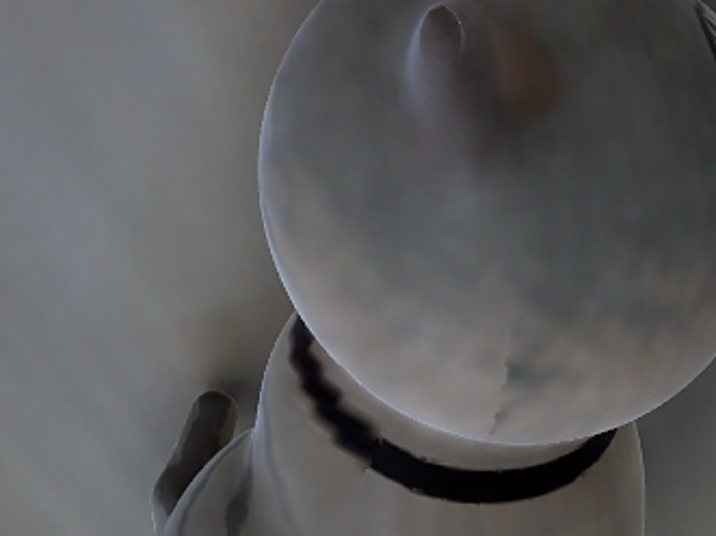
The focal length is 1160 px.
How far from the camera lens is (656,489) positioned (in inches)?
6.71

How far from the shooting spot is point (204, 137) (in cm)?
13.4

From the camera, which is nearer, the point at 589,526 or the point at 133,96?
the point at 589,526

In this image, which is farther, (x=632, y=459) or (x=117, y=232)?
(x=117, y=232)

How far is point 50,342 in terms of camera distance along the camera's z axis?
0.512ft

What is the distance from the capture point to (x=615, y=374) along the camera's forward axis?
0.086 m

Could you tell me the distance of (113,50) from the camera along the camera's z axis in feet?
0.416

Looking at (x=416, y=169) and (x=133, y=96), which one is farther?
(x=133, y=96)

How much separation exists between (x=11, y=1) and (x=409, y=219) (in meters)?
0.062

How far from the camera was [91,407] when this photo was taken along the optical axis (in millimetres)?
164

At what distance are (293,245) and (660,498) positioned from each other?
0.328 feet

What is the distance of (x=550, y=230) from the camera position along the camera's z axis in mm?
81

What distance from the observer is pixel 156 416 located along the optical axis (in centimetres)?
16.5

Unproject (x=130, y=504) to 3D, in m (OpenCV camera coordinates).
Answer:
(-0.034, 0.035, 0.177)

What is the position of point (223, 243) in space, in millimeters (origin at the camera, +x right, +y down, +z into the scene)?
(-16, -3, 144)

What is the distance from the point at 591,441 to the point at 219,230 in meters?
0.057
